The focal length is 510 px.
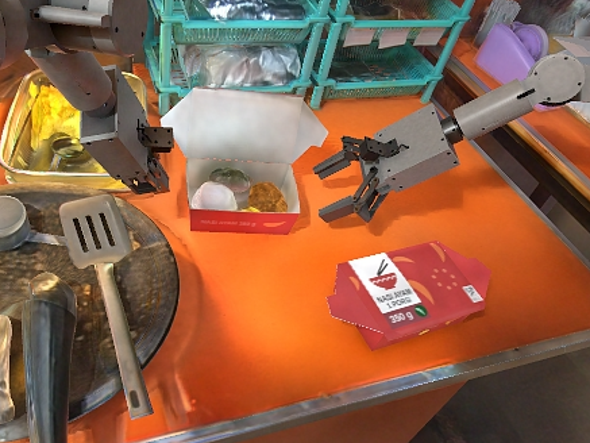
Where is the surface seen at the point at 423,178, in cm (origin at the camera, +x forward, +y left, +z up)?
(71.8, -17.5, 5.9)

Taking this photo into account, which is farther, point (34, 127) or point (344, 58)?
point (344, 58)

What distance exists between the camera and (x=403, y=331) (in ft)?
2.122

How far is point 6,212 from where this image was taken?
610mm

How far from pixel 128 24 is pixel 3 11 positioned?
101 millimetres

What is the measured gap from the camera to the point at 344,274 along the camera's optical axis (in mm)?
686

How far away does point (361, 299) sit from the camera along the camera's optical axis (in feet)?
2.177

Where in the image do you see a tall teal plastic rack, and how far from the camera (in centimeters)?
(340, 29), 94.3 centimeters

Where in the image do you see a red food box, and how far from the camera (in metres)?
[390,291], 0.681 metres

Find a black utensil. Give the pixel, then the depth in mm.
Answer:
(50,378), 459 mm

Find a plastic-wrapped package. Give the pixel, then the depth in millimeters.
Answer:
[203, 2], 829 millimeters

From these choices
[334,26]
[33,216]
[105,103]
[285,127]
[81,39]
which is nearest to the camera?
[81,39]

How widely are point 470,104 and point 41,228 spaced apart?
1.936ft

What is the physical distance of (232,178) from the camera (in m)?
0.787

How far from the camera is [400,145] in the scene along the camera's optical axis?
2.322 ft

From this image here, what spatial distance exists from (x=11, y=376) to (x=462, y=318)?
567mm

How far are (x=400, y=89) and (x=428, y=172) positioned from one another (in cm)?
47.9

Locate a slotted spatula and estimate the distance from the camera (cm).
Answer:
(104, 277), 60.6 cm

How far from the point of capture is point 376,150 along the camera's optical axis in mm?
717

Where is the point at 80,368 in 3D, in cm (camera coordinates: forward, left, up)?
(53.4, 23.0, -15.7)

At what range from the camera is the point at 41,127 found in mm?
821

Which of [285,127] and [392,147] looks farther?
[285,127]
